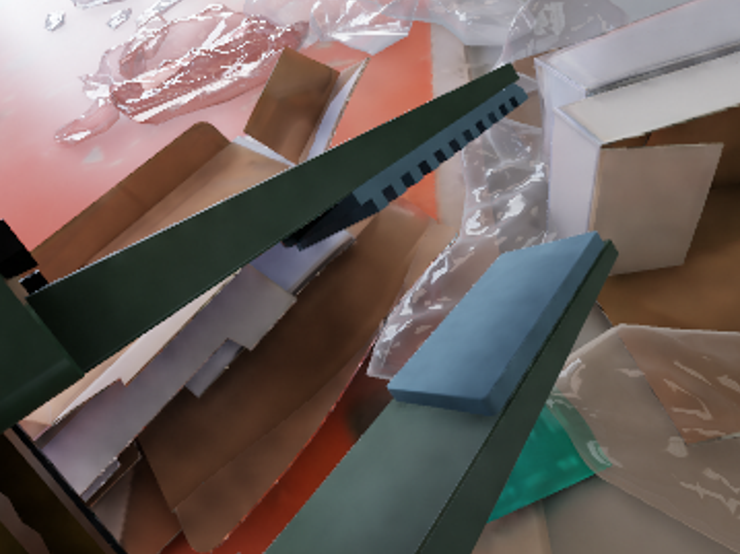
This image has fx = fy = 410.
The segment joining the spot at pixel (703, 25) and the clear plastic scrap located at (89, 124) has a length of five hundred ninety millimetres.
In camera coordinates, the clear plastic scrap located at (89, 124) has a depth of four hundred seventy-seven millimetres.
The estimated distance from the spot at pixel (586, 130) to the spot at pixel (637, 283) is ninety-six millimetres.
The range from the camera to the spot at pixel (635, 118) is one hundred eighty-two millimetres.
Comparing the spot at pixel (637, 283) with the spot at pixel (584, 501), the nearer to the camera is the spot at pixel (584, 501).
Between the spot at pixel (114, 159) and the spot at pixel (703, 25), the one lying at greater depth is the spot at pixel (114, 159).
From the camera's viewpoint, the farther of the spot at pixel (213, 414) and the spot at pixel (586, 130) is the spot at pixel (213, 414).
